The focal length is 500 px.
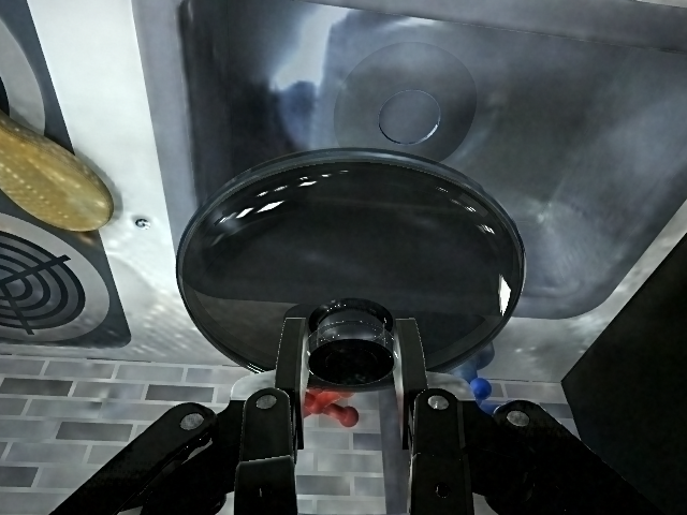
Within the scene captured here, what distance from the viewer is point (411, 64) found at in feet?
0.89

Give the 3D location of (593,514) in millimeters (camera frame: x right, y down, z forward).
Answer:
(49, 50, 98)

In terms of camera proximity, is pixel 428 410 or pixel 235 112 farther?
pixel 235 112

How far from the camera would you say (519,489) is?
12.1 cm

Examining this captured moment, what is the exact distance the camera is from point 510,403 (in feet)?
0.41

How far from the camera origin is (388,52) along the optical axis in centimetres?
26.5

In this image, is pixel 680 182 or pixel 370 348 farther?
pixel 680 182

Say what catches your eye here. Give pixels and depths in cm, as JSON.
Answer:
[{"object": "wooden spoon", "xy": [41, 166], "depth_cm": 21.9}]

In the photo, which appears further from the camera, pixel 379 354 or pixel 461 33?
pixel 461 33

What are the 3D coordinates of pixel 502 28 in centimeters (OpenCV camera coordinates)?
(6.0, -8.6, 18.8)

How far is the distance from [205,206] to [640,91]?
0.766ft

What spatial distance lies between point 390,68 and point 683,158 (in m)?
0.15

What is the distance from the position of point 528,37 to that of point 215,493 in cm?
25.6

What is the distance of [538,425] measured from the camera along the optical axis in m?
0.12

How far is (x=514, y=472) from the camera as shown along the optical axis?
0.394 feet

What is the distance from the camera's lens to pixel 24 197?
232mm

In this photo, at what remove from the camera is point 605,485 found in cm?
10.2

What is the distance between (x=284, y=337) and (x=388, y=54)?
0.18 meters
